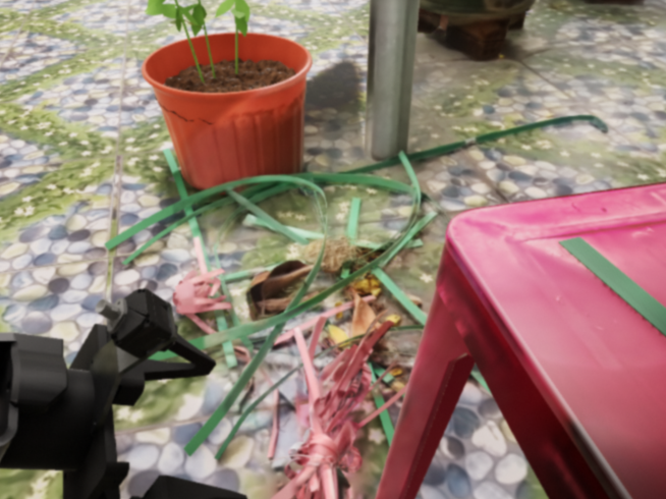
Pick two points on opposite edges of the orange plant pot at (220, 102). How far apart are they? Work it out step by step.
Physical size ≈ 34.1 cm
Opposite edges: (141, 67), (306, 77)
Apparent size = √((306 − 141)² + (77 − 67)²) = 165 px
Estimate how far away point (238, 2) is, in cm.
133.9
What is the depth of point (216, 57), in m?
1.451
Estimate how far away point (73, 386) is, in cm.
36.0
